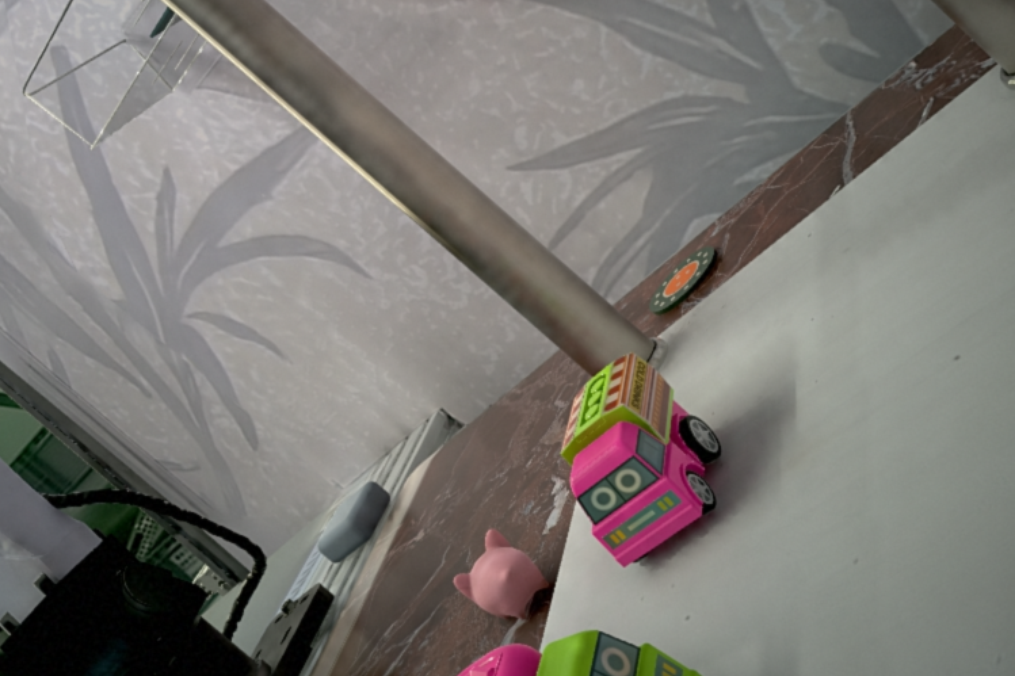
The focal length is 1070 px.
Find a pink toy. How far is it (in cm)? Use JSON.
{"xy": [492, 585], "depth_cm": 47.4}
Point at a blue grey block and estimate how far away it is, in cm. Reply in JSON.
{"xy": [344, 541], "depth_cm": 79.8}
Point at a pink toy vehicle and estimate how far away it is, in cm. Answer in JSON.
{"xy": [614, 450], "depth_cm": 26.3}
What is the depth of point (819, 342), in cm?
28.2
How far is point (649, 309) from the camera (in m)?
0.64
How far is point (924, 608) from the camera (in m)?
0.18
